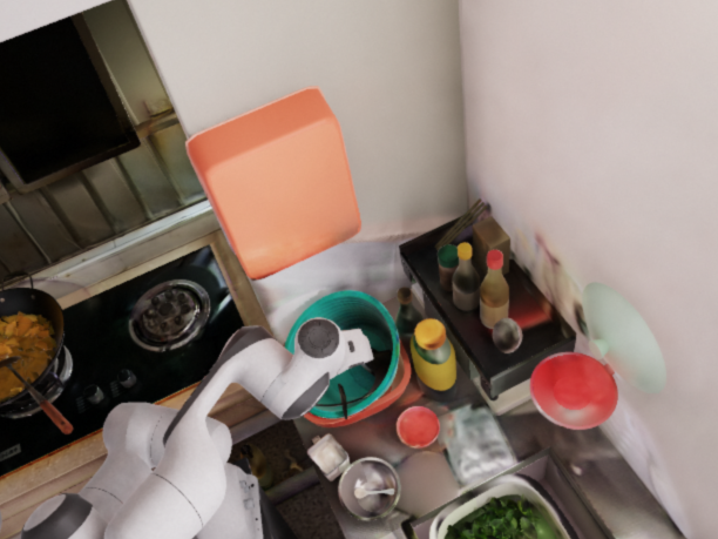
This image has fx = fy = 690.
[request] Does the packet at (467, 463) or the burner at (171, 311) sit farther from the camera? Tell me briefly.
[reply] Looks like the burner.
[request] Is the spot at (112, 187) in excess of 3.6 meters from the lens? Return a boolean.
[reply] false
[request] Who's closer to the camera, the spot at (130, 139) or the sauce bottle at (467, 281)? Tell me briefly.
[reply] It's the sauce bottle at (467, 281).
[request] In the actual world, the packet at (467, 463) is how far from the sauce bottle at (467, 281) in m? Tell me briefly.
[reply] 0.39 meters or so.
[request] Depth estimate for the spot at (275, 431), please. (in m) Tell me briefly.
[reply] Looks like 2.35 meters.
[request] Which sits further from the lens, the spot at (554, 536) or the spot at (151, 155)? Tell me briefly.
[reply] The spot at (151, 155), I'd say.
